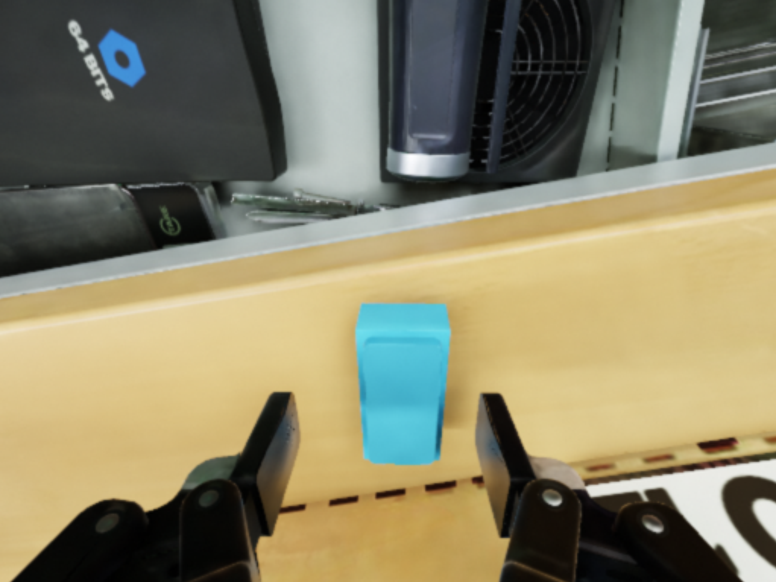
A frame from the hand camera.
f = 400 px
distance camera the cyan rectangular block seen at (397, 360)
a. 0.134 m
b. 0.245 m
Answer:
a
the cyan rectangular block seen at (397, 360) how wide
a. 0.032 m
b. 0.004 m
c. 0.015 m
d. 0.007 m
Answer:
a
